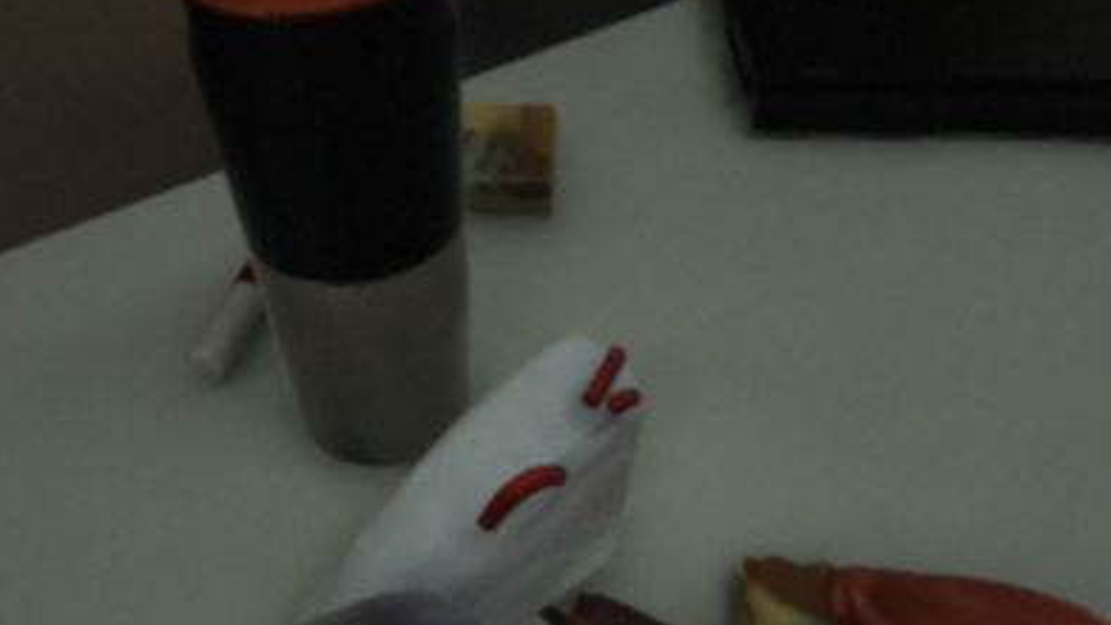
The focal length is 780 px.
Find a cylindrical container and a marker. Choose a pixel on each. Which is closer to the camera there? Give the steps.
Cylindrical container: pixel (362, 157), depth ≈ 19.6 cm
Marker: pixel (225, 330), depth ≈ 32.5 cm
Depths: 19.6 < 32.5
Closer: cylindrical container
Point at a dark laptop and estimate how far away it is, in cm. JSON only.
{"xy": [924, 55], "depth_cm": 44.2}
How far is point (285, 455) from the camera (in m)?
0.300
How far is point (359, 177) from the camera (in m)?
0.200
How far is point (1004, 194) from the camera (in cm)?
40.2
